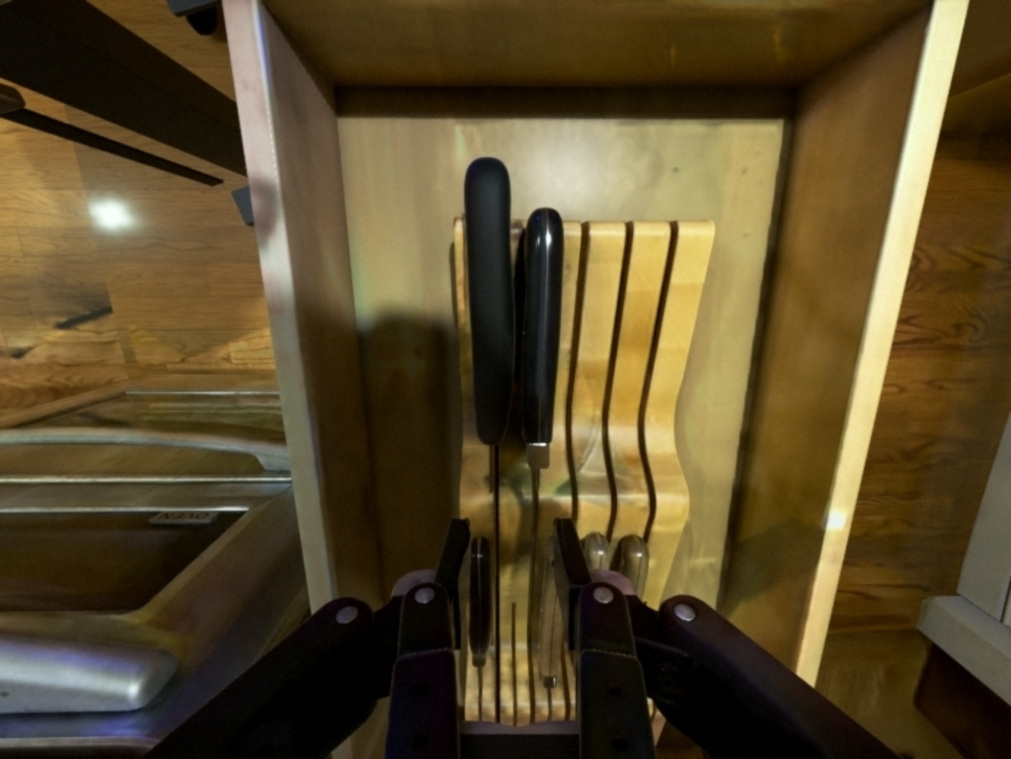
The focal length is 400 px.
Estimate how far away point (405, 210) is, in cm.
24.2
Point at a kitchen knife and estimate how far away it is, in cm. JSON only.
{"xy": [538, 435], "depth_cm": 21.1}
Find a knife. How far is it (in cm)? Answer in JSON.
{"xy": [485, 239], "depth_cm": 18.2}
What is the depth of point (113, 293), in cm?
99.0
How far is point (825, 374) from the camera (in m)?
0.212
